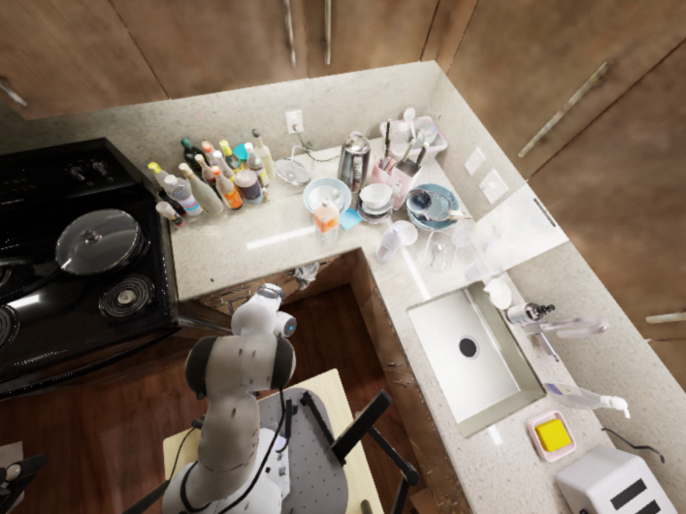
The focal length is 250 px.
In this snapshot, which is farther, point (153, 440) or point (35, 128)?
point (153, 440)

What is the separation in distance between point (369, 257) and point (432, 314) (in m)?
0.43

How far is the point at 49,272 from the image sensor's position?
1003mm

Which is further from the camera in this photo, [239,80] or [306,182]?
[306,182]

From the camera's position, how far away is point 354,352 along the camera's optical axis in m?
1.81

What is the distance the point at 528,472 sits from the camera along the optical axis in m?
0.88

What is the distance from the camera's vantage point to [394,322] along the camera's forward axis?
105.2cm

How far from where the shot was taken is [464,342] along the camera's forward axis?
3.880 feet

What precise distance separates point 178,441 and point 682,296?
1.40 meters

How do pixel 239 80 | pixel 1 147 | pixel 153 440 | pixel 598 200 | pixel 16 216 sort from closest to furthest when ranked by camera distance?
pixel 598 200 → pixel 239 80 → pixel 1 147 → pixel 16 216 → pixel 153 440

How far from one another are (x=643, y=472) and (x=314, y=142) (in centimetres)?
178.0

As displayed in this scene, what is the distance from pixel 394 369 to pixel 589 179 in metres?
1.17

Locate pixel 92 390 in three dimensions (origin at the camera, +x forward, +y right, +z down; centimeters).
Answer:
(164.8, -155.1, 83.1)

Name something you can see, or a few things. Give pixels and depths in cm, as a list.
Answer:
- soap bottle (518, 316): 100.8 cm
- white toaster (612, 481): 76.7 cm
- pan lid (105, 250): 94.9 cm

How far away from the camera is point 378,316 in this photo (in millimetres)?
1322

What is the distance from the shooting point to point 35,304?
95.9 centimetres

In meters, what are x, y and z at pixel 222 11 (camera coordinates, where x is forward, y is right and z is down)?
(0.526, -0.248, -0.516)

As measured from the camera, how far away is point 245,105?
3.340ft
